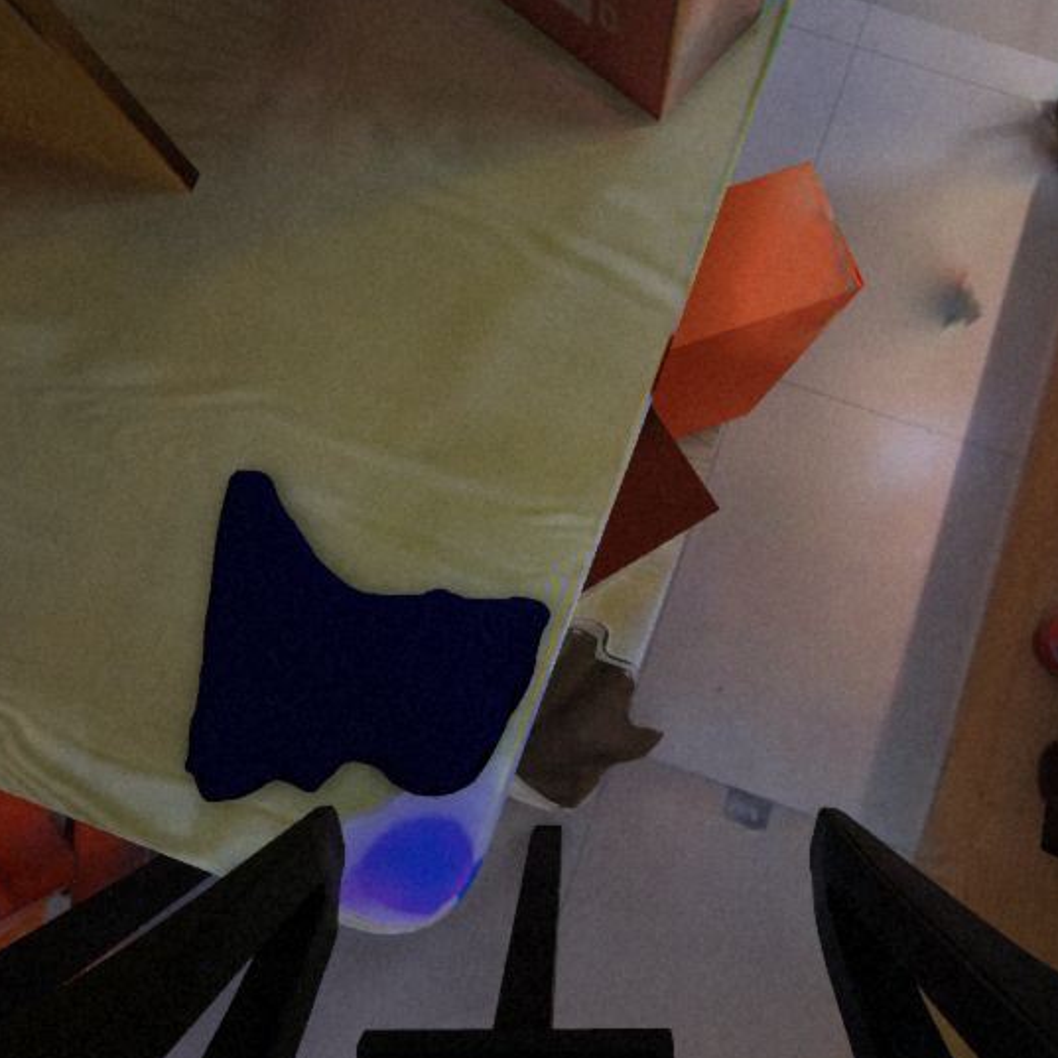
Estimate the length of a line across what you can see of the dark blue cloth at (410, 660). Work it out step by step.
Real size ~ 17.5 cm
Opposite edges: (202, 632), (531, 677)
Size in the image = sqrt((531 - 202)**2 + (677 - 632)**2) = 332 px
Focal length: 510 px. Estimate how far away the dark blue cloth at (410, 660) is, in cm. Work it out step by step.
Depth = focal length * real size / size in the image = 510 * 17.5 / 332 = 26.9 cm
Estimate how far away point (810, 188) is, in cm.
40.0
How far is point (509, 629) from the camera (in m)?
0.269
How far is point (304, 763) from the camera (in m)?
0.261
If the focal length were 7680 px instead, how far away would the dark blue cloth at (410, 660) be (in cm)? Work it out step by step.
Depth = focal length * real size / size in the image = 7680 * 17.5 / 332 = 404.8 cm
